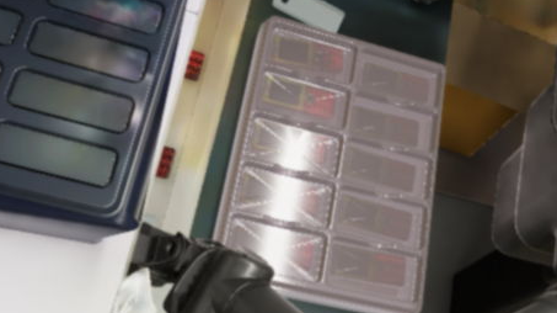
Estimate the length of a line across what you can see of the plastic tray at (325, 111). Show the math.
Actual size ≈ 35.6 cm
Opposite edges: (237, 143), (433, 186)
Apparent size = √((433 - 237)² + (186 - 143)²) = 201 px
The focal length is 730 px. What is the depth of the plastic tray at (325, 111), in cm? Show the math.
Depth = focal length × actual size / apparent size = 730 × 35.6 / 201 = 129.3 cm
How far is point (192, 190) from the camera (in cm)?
125.2
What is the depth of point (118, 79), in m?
0.75
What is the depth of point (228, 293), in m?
0.88
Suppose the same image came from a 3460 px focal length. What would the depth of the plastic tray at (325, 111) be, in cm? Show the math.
Depth = focal length × actual size / apparent size = 3460 × 35.6 / 201 = 612.8 cm
